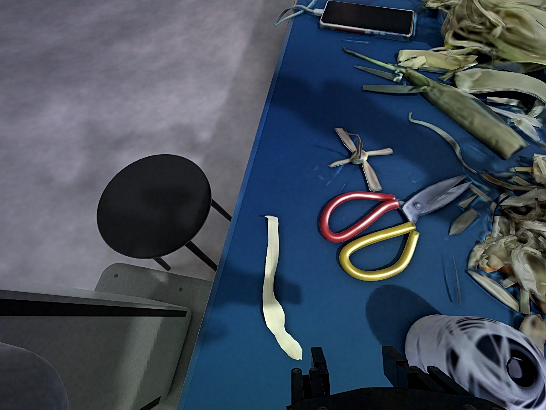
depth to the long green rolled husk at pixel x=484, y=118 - 36.0 cm
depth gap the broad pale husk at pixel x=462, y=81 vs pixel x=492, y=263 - 11.6 cm
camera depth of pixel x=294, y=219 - 33.5 cm
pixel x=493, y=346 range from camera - 18.4 cm
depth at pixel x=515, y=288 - 29.0 cm
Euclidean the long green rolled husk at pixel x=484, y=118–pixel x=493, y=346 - 31.9 cm
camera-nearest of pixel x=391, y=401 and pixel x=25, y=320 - pixel x=391, y=401
